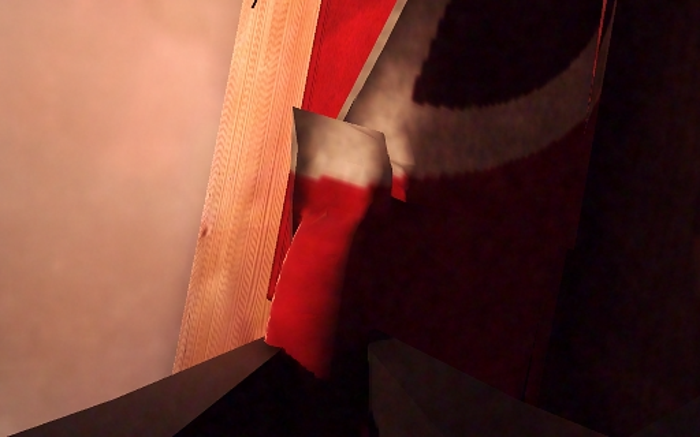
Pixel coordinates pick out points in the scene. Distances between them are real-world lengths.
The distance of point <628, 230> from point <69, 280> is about 60.8 centimetres.
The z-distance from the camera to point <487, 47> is 12.2 centimetres.
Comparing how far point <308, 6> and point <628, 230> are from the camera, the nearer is point <628, 230>.
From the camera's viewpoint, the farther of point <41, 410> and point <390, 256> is point <41, 410>.
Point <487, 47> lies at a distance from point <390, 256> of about 5.5 centimetres.
